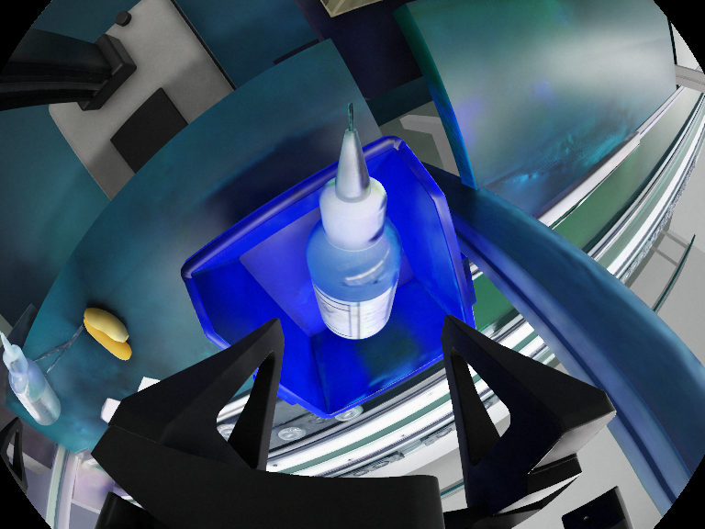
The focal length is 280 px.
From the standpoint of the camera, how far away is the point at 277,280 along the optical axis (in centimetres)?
21.7

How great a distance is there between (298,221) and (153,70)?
2.214 ft

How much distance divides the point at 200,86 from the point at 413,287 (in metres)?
0.669

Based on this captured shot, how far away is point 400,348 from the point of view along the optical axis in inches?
8.56

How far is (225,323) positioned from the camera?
144mm

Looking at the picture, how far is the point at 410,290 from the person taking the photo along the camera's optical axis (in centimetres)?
25.0

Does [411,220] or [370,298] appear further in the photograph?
[411,220]

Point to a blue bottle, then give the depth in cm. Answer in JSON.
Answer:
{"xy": [368, 290], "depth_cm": 14.4}

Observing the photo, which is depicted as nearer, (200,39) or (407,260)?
(407,260)

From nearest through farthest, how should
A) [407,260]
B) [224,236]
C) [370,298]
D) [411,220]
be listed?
[224,236] → [370,298] → [411,220] → [407,260]

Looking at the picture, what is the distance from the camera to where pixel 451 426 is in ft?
1.673

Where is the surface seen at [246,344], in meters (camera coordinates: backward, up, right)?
(-0.083, -0.026, -0.035)

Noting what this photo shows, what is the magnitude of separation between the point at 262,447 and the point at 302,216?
15.3cm

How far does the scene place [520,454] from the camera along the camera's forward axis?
0.047 m

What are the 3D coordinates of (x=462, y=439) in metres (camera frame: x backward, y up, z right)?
(-0.083, -0.065, 0.041)

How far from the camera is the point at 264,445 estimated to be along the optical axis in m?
0.085

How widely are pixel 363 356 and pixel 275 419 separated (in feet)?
0.585

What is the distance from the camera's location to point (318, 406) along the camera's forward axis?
195 mm
